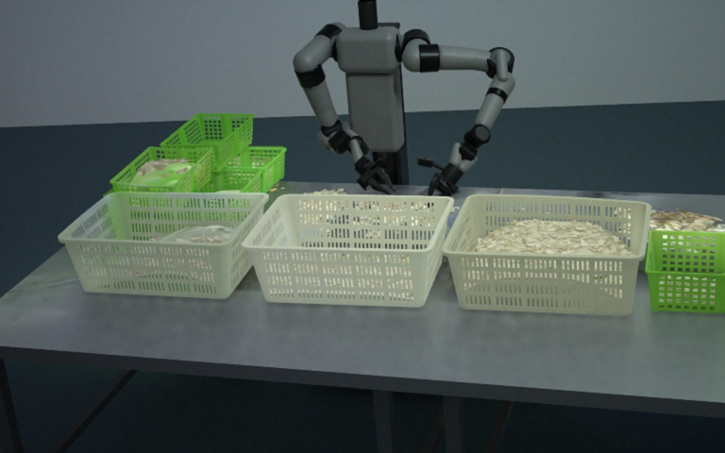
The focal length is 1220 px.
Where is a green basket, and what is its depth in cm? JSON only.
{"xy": [216, 187], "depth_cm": 408.5}
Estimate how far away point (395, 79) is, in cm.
394.5
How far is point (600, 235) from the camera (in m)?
3.26
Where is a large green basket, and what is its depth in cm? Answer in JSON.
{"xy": [651, 264], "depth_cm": 317.0}
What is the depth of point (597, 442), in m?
3.87
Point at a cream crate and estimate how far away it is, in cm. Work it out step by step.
Pixel: (460, 238)
Edge pixels: (440, 249), (643, 258)
Span in the image = sqrt((643 - 440)^2 + (258 - 249)^2) = 203 px
Real span ≈ 50.8 cm
Depth = focal length * real span / span in the image = 1220 * 50.8 / 203 = 305.3 cm
